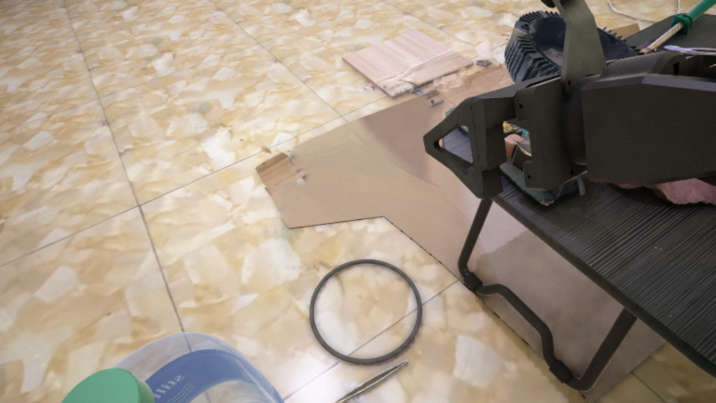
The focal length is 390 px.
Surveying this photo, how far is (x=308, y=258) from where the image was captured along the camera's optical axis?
69.0 cm

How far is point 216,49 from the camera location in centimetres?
125.9

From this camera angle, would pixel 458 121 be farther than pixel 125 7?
No

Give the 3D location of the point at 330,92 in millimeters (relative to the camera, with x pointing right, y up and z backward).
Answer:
(-73, 290, -1044)

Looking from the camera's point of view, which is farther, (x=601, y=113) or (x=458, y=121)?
(x=458, y=121)

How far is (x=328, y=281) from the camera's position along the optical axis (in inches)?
25.85

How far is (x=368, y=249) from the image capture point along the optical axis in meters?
0.694

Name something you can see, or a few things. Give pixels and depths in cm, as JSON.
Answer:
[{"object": "rubber seal", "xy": [320, 284], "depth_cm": 64.4}, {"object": "flattened carton", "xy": [395, 68], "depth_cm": 108.2}, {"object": "green handled soldering iron", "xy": [677, 26], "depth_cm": 61.0}]

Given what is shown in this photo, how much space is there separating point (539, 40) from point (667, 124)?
0.411 m

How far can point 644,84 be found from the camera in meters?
0.191

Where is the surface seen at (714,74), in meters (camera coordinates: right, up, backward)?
(0.160, 0.057, -0.175)

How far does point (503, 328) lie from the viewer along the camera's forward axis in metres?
0.582

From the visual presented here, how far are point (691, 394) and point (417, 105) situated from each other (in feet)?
2.389

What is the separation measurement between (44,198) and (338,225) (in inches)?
25.59

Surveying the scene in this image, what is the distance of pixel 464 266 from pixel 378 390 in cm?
22.9

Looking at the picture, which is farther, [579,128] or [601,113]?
[579,128]

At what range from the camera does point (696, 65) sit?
0.222 meters

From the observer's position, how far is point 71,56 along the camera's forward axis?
1299mm
